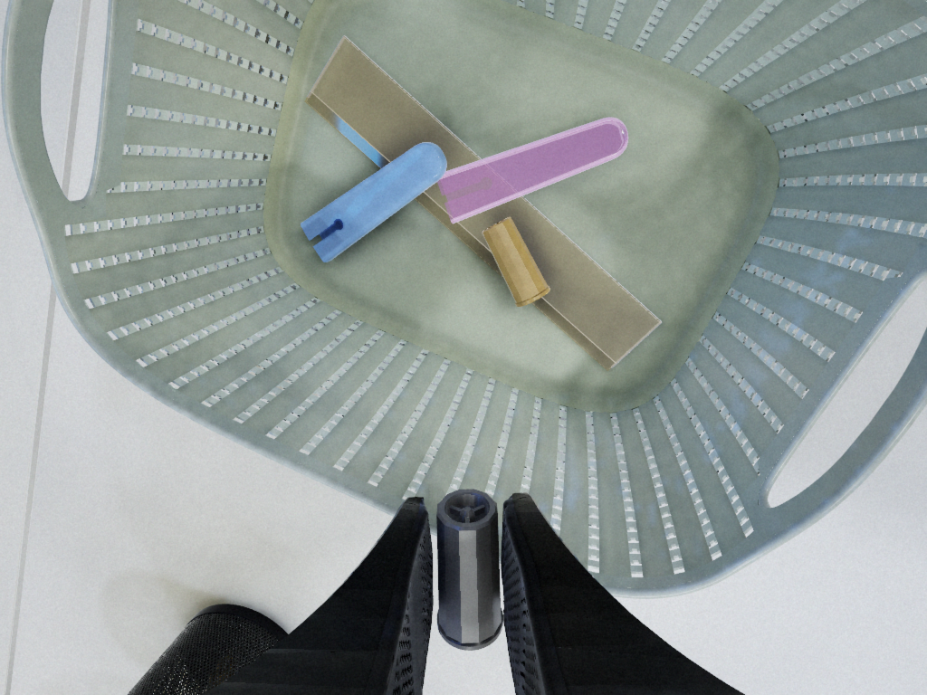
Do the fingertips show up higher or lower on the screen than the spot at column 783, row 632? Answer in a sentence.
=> The fingertips are higher in the image.
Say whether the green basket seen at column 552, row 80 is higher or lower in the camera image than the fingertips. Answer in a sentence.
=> In the camera image, the green basket seen at column 552, row 80 appears higher than the fingertips.
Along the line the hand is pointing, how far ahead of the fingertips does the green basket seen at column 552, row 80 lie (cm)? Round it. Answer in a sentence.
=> The forward offset of the green basket seen at column 552, row 80 from the gripper's fingertips along the approach axis is 11 centimetres.
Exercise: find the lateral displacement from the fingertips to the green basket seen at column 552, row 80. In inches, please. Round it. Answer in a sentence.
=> The left/right gap between the gripper fingers and the green basket seen at column 552, row 80 measures 1 inch right.
